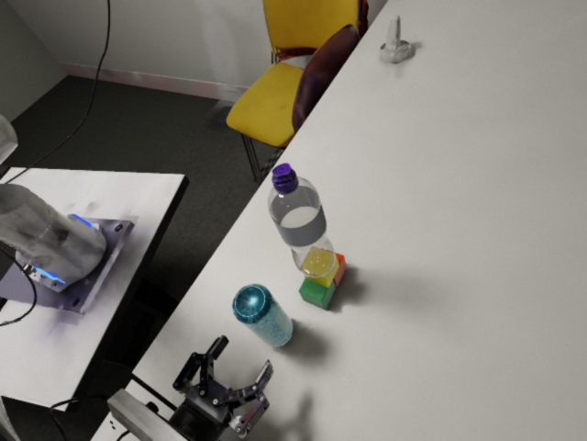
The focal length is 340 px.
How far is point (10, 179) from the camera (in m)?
1.137
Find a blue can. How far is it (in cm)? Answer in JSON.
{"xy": [250, 299], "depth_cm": 52.8}
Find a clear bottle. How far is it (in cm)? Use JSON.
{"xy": [305, 227], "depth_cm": 45.0}
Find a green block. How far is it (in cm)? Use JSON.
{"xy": [321, 294], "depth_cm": 61.9}
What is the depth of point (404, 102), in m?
0.925
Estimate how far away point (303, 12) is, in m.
1.373
